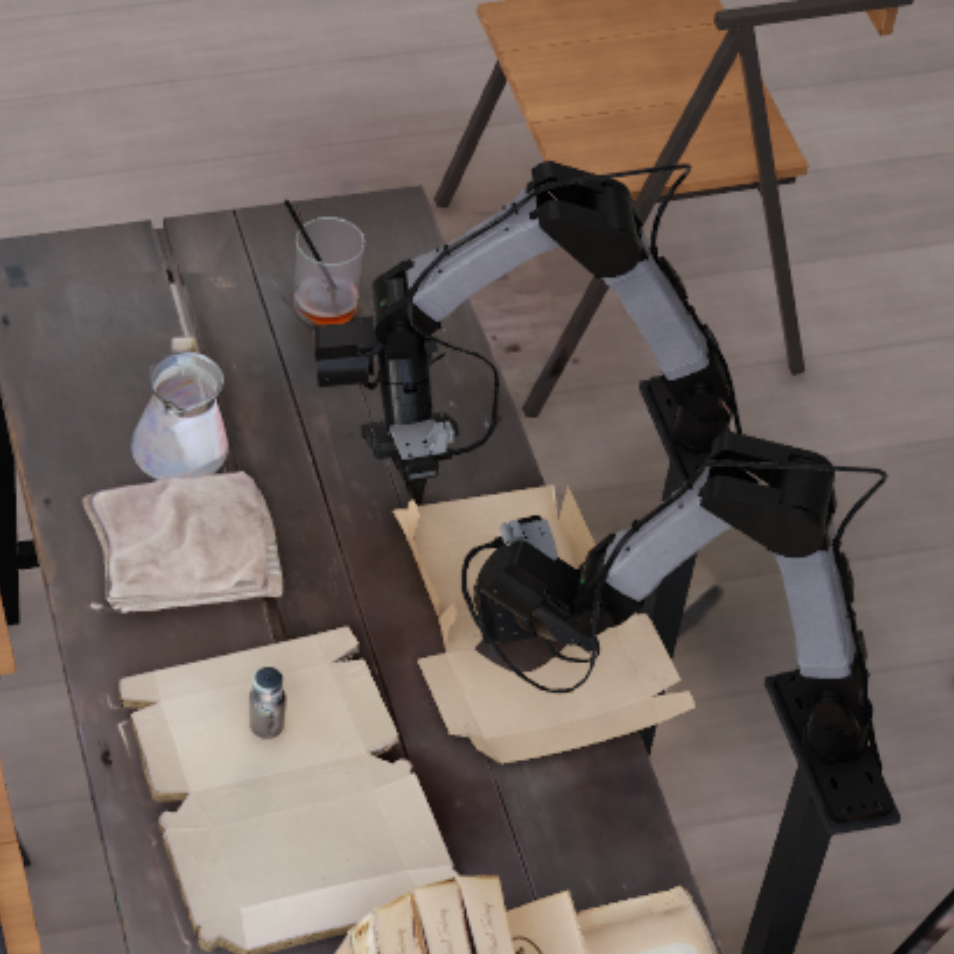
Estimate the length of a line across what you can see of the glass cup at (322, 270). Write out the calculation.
Physical size ~ 8.0 cm
Edge pixels: (296, 269), (361, 273)
Apparent size = sqrt((361 - 296)**2 + (273 - 269)**2) = 65 px
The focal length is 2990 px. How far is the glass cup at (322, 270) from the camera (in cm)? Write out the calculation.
Depth = focal length * physical size / apparent size = 2990 * 8.0 / 65 = 368.0 cm
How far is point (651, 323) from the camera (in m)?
3.35
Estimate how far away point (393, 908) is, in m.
2.92
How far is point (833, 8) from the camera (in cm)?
398.0
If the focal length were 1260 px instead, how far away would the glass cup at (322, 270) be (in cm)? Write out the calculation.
Depth = focal length * physical size / apparent size = 1260 * 8.0 / 65 = 155.1 cm
